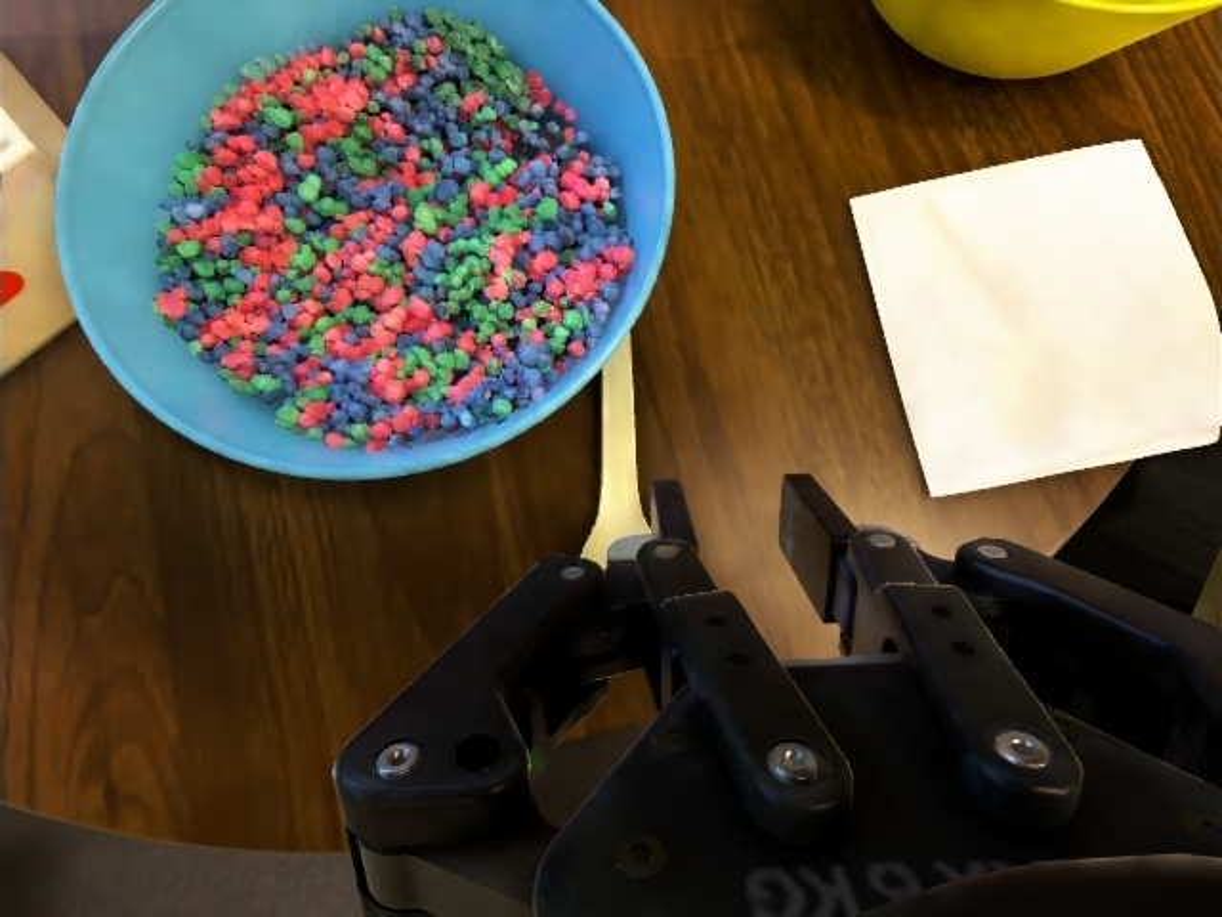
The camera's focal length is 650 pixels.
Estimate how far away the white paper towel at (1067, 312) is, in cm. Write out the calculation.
True span ≈ 12.8 cm
Edge pixels: (889, 351), (1206, 282)
Span in pixels = √((1206 - 889)² + (351 - 282)²) = 324 px
Distance from the camera = focal length · true span / span in pixels = 650 · 12.8 / 324 = 25.7 cm
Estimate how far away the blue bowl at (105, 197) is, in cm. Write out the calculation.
True span ≈ 17.2 cm
Edge pixels: (57, 239), (667, 239)
Span in pixels = 667 - 57 = 610 px
Distance from the camera = focal length · true span / span in pixels = 650 · 17.2 / 610 = 18.3 cm
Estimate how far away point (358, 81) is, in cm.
21.8
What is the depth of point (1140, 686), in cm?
10.8
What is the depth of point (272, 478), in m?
0.238
